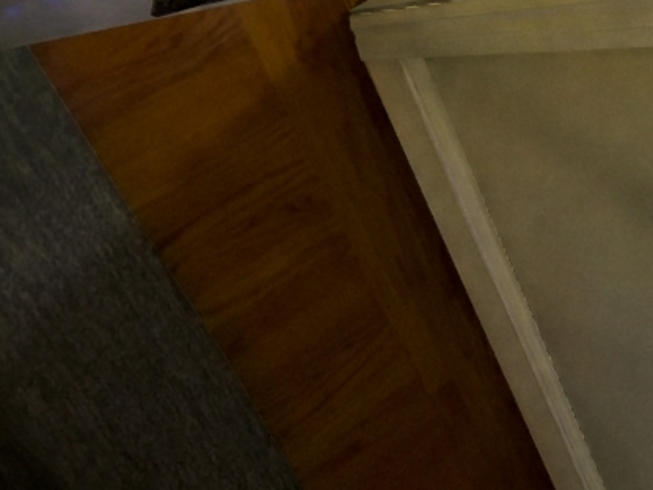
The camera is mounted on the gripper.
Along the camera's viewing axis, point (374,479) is 1.42 metres out.
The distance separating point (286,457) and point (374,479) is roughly 0.16 metres.
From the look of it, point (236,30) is 1.22 metres from the camera.
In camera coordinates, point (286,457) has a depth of 1.34 metres.
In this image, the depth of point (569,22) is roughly 0.91 metres.
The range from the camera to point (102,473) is 1.21 metres.
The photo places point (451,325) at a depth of 1.45 metres.
